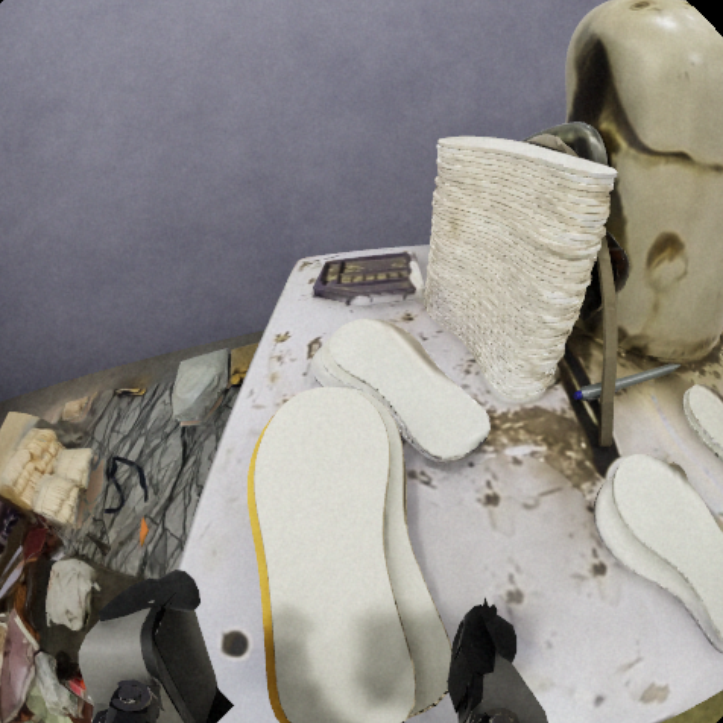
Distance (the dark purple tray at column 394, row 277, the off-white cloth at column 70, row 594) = 1.277 m
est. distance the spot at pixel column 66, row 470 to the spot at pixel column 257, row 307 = 1.149 m
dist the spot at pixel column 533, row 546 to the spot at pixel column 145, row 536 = 1.293 m
